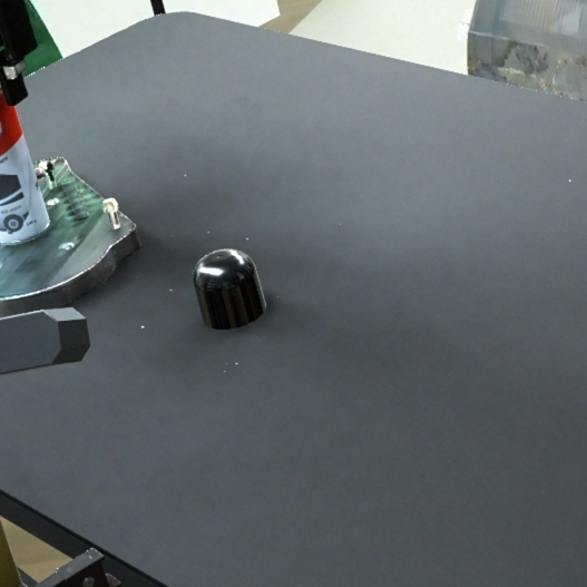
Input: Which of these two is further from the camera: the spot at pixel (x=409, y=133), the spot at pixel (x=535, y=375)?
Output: The spot at pixel (x=409, y=133).
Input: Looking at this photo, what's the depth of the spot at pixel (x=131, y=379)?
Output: 1.66 m.
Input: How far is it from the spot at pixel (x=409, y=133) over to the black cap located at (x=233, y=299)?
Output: 0.35 m.
